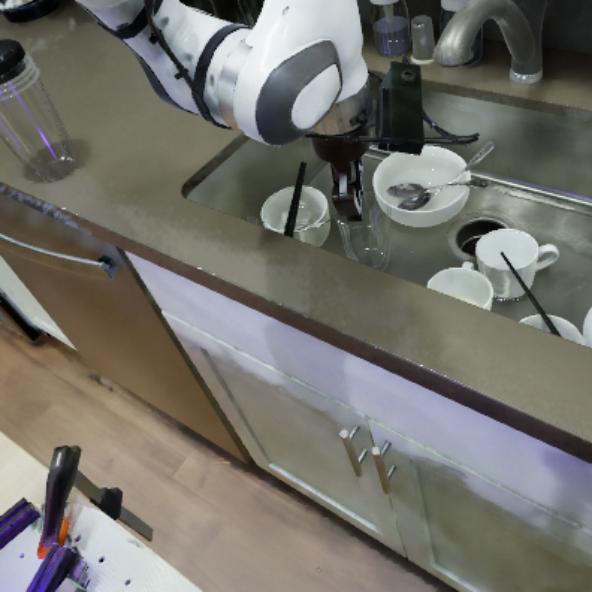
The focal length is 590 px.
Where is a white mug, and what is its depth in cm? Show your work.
Pixel: (510, 242)
Edge pixels: (482, 237), (533, 280)
Apparent size = √((533 − 482)² + (280 − 237)²) = 67 px
Physical size ≈ 9.5 cm
Distance = focal length × physical size ÷ apparent size = 590 × 9.5 ÷ 67 = 83.7 cm
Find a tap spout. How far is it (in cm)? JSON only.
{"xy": [504, 12], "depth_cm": 78.7}
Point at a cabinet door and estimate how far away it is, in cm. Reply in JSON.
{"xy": [283, 435], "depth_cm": 112.6}
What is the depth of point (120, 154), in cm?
96.6
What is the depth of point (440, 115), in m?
1.034
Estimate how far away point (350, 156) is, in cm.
69.8
